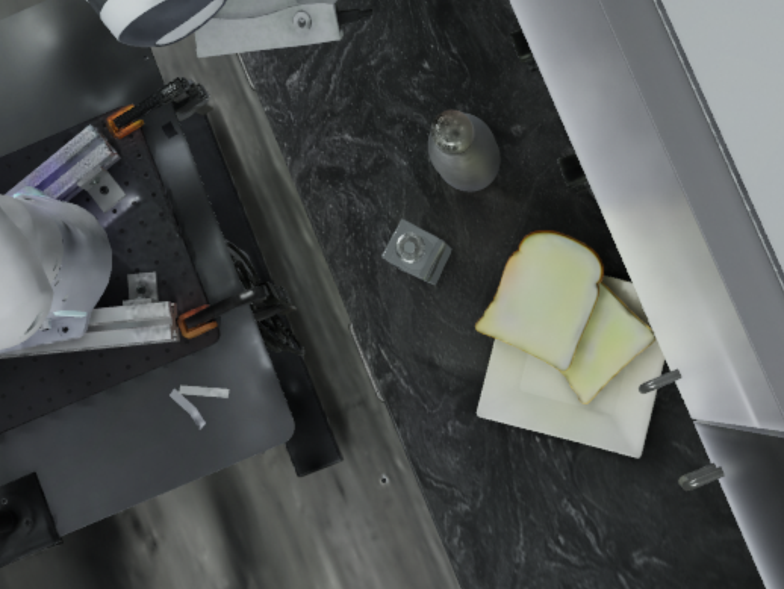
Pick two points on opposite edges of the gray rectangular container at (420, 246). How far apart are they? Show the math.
Actual span ≈ 4.5 cm
Edges: (407, 272), (428, 233)
Span in pixels = √((428 − 407)² + (272 − 233)²) = 44 px
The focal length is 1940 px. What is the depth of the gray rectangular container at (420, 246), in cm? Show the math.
Depth = focal length × actual span / span in pixels = 1940 × 4.5 / 44 = 198.4 cm
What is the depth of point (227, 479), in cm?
300.1
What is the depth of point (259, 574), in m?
2.98
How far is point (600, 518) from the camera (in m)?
2.09
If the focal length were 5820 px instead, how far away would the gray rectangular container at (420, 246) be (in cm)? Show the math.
Depth = focal length × actual span / span in pixels = 5820 × 4.5 / 44 = 595.2 cm
